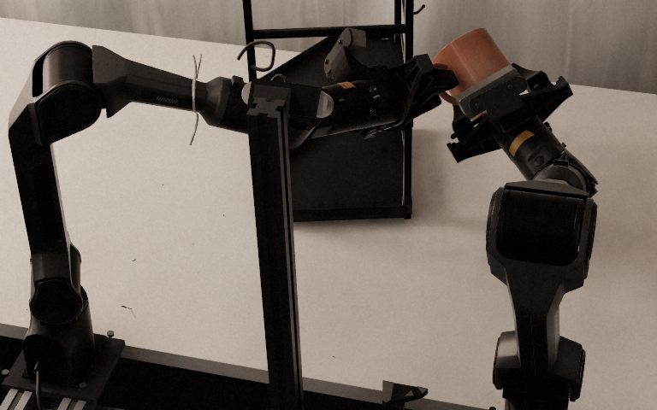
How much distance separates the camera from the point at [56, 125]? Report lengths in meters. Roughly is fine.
1.4 meters.
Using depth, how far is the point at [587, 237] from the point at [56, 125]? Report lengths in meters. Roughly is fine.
0.6 meters.
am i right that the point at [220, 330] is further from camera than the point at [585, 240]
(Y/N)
Y.
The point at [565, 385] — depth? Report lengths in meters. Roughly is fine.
1.4 meters.
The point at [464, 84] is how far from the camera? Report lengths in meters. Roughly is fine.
1.6 meters.
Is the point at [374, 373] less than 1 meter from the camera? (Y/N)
N.
